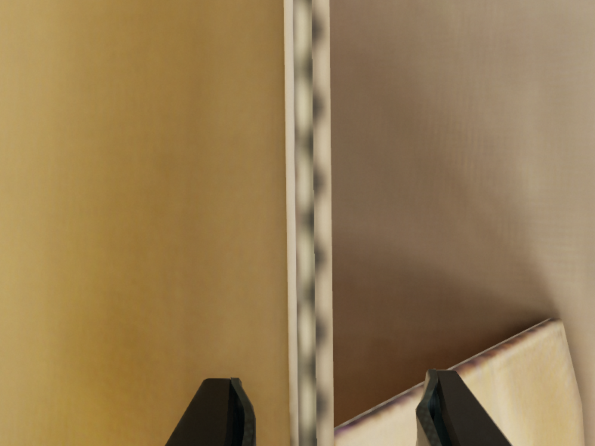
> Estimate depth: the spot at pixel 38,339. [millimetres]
200 mm
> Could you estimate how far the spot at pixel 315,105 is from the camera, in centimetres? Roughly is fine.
10 cm
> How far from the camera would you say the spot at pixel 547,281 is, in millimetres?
266 mm
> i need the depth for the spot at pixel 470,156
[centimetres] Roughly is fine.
28 cm
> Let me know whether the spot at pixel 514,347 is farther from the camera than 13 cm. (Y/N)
Y
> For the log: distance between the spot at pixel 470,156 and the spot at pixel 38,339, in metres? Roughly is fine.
0.12 m
